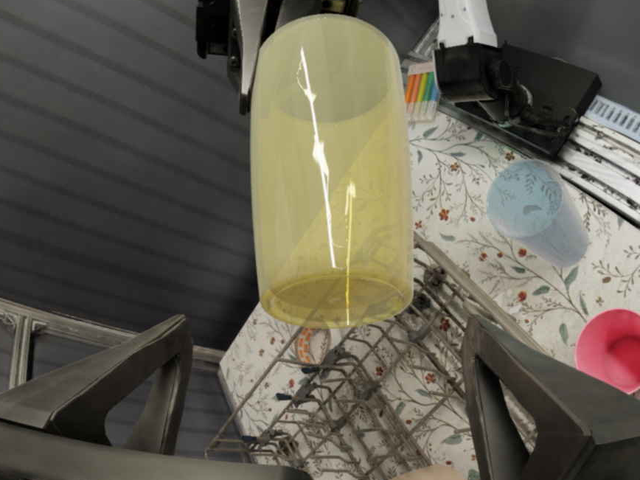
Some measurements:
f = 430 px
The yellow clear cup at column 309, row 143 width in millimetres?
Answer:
68 mm
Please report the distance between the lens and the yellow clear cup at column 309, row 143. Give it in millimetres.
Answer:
162 mm
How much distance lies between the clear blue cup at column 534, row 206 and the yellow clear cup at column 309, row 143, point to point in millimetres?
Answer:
384 mm
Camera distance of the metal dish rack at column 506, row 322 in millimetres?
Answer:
349 mm
